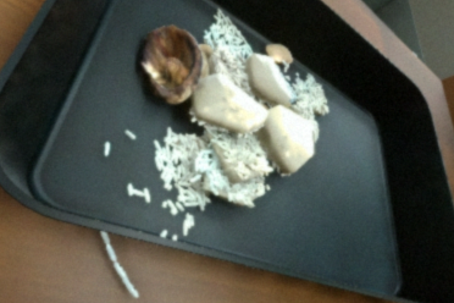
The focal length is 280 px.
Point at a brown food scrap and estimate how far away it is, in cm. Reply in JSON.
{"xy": [170, 48], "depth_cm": 15.2}
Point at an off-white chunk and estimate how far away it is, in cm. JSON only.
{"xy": [260, 81], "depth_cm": 16.4}
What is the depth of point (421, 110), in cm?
24.6
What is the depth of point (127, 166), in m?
0.125
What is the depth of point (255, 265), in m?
0.095
